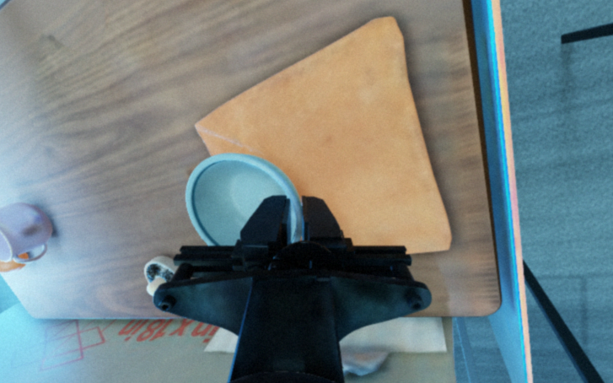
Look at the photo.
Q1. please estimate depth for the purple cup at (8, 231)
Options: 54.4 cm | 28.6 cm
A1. 28.6 cm

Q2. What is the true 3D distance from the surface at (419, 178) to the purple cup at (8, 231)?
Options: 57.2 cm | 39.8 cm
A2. 39.8 cm

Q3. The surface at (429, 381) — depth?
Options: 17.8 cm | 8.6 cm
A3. 17.8 cm

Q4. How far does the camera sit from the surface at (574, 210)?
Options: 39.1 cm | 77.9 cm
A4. 77.9 cm

